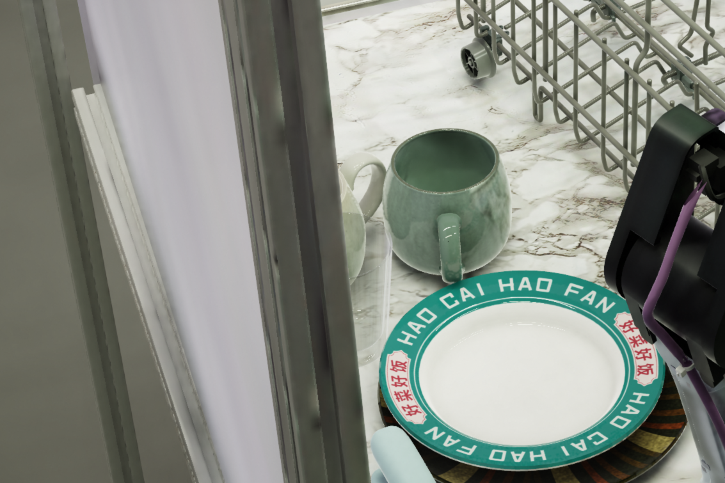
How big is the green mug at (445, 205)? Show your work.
Actual size ~ 9.8 cm
Opposite edges: (382, 205), (511, 205)
Size in pixels = 511 - 382 = 129 px
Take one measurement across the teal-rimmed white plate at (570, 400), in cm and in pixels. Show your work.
Actual size ~ 20.5 cm
Opposite edges: (378, 370), (665, 370)
Size in pixels = 665 - 378 = 287 px
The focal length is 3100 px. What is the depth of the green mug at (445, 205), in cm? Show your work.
Distance from the camera = focal length * actual size / size in pixels = 3100 * 9.8 / 129 = 235.5 cm
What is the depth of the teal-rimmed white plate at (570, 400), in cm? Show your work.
Distance from the camera = focal length * actual size / size in pixels = 3100 * 20.5 / 287 = 221.4 cm
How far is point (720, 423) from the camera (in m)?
1.83
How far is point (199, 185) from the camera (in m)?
1.87
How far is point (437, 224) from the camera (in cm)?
229.5
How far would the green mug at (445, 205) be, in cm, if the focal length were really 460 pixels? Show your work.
Distance from the camera = focal length * actual size / size in pixels = 460 * 9.8 / 129 = 34.9 cm
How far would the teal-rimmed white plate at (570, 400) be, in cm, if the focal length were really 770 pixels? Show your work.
Distance from the camera = focal length * actual size / size in pixels = 770 * 20.5 / 287 = 55.0 cm
